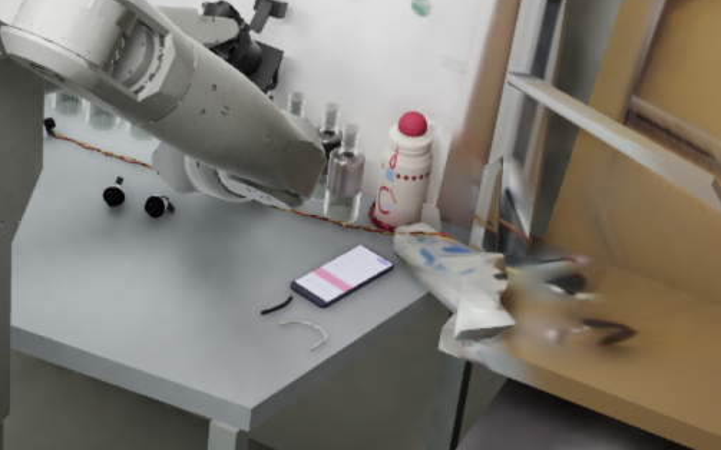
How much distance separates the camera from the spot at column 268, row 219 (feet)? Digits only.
9.3
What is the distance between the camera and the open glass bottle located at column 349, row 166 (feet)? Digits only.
9.2
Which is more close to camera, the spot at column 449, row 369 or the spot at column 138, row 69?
spot at column 138, row 69
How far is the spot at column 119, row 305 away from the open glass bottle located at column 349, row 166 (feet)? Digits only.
1.3
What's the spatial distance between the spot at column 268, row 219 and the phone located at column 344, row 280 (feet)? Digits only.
0.6
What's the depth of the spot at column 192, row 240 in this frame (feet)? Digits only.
9.1
